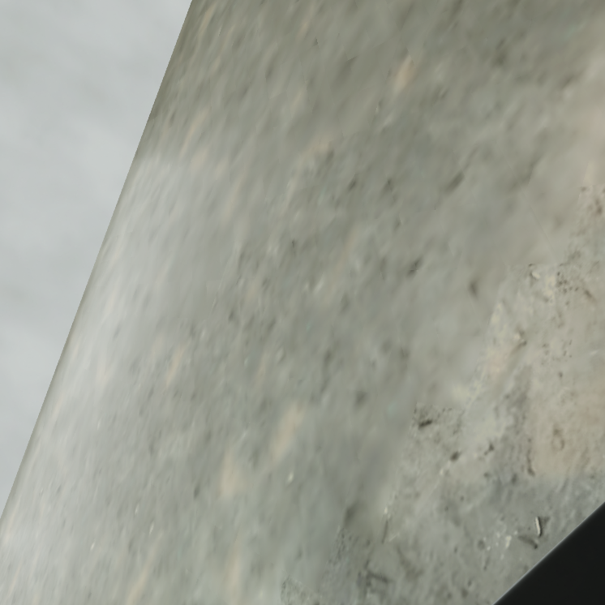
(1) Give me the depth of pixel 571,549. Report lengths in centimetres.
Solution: 19.7 centimetres
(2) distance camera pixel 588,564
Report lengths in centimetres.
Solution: 19.1 centimetres
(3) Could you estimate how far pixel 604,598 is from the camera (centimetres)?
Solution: 18.2 centimetres
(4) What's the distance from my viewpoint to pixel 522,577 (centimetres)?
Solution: 19.6 centimetres
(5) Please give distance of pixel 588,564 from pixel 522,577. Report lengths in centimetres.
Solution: 1.5 centimetres
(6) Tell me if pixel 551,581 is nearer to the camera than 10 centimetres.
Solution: no
